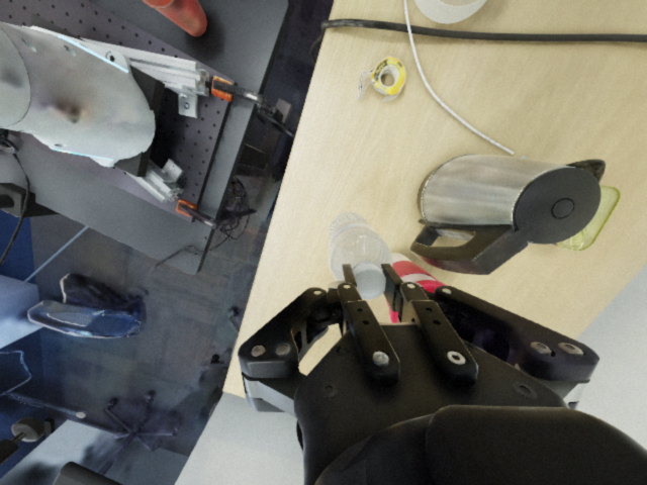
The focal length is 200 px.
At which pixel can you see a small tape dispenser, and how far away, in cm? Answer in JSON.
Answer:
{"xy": [367, 78], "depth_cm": 31.6}

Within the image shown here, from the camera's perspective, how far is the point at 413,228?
40.0cm

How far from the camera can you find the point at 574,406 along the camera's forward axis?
0.07m

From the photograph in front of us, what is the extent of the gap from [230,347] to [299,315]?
1815 millimetres

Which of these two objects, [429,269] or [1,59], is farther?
[429,269]

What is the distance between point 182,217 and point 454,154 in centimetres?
57.7

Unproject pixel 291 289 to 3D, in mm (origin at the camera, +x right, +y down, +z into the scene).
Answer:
(-73, 108, 455)

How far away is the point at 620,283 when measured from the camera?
16.07 inches

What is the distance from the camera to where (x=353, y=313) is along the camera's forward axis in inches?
3.52

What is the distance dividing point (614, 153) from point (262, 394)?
630mm

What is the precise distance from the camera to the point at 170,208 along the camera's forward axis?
0.45 meters

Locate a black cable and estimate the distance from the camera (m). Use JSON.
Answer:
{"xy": [619, 37], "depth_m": 0.293}

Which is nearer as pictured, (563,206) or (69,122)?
(563,206)

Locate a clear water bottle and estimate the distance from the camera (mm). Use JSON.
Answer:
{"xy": [356, 239], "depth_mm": 180}

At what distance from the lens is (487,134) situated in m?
0.35

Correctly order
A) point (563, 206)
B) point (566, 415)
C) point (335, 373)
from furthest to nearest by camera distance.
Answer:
point (563, 206) > point (335, 373) > point (566, 415)

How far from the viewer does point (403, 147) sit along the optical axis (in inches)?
14.12

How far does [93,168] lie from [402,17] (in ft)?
2.19

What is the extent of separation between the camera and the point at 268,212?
1239mm

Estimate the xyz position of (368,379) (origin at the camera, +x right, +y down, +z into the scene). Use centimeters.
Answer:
(1.5, 4.6, 6.6)
